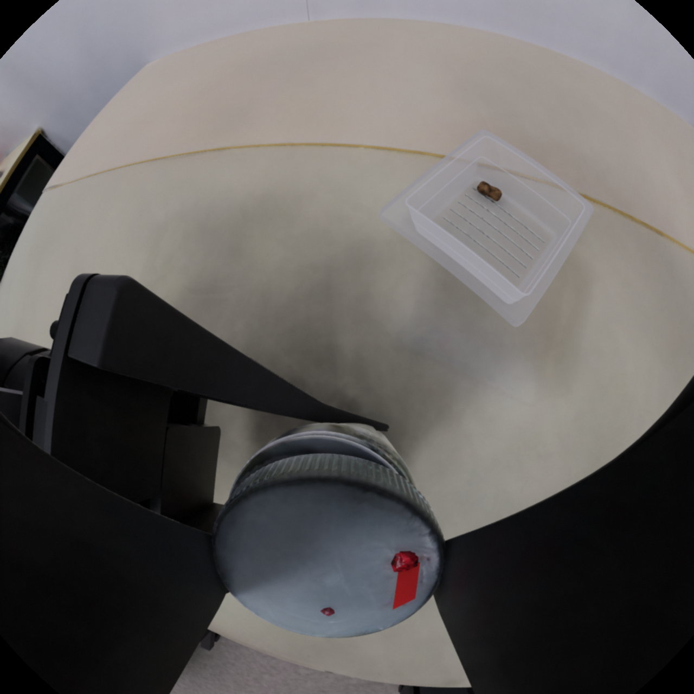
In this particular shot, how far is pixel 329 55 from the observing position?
11.18 inches

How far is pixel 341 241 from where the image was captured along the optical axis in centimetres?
20.6

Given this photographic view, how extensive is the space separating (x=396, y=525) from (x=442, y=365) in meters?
0.138

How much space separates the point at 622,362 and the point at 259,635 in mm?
326

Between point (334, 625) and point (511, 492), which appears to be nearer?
point (334, 625)

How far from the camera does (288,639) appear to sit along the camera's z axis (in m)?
0.145

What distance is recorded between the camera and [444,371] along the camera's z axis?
0.178m

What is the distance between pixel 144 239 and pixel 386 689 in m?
1.508

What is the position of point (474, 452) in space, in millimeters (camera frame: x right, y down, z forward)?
(75, 62, 165)

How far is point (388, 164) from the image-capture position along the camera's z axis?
22.0cm

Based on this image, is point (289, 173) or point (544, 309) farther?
point (289, 173)

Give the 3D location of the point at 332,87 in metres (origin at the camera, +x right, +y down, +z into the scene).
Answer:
(-0.016, -0.288, 0.259)

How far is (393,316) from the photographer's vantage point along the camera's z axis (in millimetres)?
190

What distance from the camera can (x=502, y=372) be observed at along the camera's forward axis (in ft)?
0.570

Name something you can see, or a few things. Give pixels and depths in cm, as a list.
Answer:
- clear plastic box [511,271]: 18.6 cm

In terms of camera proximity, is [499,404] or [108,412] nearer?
[108,412]

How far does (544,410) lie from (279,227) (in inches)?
8.74

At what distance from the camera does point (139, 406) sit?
3.03 inches
